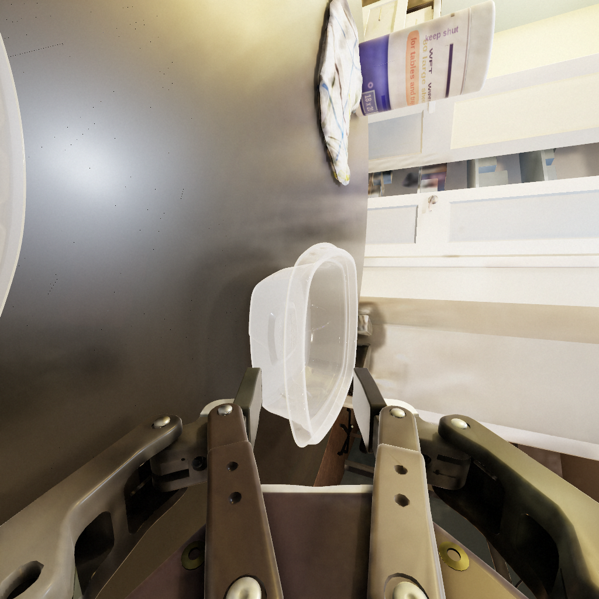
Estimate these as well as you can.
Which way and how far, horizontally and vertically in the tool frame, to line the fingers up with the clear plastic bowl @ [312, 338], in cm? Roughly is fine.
Aligning the claw with the clear plastic bowl @ [312, 338] in the end effector's frame takes 1 cm right and 4 cm down.
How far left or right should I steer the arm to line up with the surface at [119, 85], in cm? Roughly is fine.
For the fingers to line up with the surface at [119, 85], the hand should shift 9 cm left.
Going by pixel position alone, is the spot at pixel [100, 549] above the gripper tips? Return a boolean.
False.
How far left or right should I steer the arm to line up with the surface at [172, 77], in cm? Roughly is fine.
For the fingers to line up with the surface at [172, 77], the hand should shift 7 cm left.
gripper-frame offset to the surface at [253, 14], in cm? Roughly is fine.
The hand-frame displacement from the fingertips to the surface at [253, 14] is 4 cm left, 25 cm up and 12 cm forward.
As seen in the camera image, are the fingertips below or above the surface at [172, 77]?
The fingertips appear below the surface at [172, 77] in the camera image.
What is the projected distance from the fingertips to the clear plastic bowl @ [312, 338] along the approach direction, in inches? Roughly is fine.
The approach-axis offset between the TCP and the clear plastic bowl @ [312, 338] is 8 in.
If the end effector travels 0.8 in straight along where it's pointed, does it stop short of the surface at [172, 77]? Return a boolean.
true
